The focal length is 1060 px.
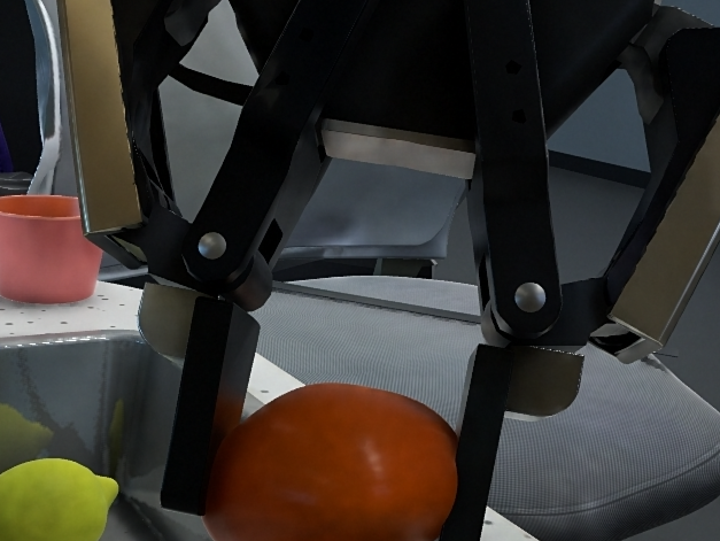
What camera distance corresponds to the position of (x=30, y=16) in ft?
2.65

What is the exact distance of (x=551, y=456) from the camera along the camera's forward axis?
0.68m

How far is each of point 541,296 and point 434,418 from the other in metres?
0.03

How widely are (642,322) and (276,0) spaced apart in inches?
3.44

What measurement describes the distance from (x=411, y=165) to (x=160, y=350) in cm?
6.0

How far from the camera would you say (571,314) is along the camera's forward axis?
181mm

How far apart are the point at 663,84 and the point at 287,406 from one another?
0.09 meters

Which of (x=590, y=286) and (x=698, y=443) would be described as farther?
(x=698, y=443)

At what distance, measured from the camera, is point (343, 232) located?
3.610 feet

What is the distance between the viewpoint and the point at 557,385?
0.587 ft

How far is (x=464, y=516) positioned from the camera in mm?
173

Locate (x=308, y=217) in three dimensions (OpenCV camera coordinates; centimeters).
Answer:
(-5.2, -5.3, 107.4)

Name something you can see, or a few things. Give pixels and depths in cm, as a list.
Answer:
- orange toy (304,470): 16.4 cm
- pink mug (23,226): 47.2 cm

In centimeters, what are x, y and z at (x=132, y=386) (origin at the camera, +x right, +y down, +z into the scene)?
(-9.5, 4.8, 44.7)

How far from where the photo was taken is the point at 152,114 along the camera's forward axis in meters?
0.22

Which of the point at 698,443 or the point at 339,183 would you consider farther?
the point at 339,183

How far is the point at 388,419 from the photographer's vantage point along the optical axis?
17.3 centimetres

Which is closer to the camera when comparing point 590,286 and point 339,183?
point 590,286
